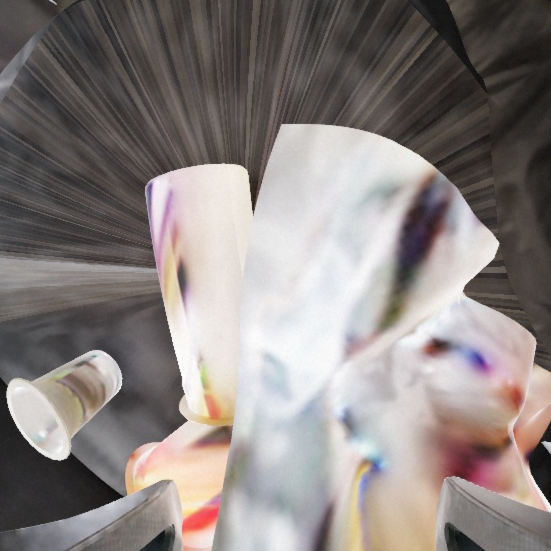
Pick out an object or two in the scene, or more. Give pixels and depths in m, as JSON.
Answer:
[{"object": "cup", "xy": [48, 399], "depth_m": 0.109}]

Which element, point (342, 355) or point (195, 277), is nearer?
point (342, 355)

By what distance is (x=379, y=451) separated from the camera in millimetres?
102

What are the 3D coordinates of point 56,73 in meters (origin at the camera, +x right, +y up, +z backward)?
(-0.125, 0.111, -0.144)

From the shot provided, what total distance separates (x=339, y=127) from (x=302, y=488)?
84 millimetres

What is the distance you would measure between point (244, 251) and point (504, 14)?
14.3 cm

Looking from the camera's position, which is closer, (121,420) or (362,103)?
(362,103)

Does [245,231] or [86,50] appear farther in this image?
[86,50]

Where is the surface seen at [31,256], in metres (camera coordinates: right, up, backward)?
(-0.141, 0.010, -0.166)

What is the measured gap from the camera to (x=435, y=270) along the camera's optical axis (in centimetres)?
6.1

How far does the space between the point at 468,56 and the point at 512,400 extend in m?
0.133

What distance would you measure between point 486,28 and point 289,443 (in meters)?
0.170

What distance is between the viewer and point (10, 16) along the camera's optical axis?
0.408 ft

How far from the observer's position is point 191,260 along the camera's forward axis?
10.4 cm

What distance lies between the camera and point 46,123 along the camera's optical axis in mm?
150

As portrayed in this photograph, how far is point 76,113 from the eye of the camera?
14.6cm

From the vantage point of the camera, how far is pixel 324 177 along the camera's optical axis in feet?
0.236

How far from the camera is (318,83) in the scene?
0.124m
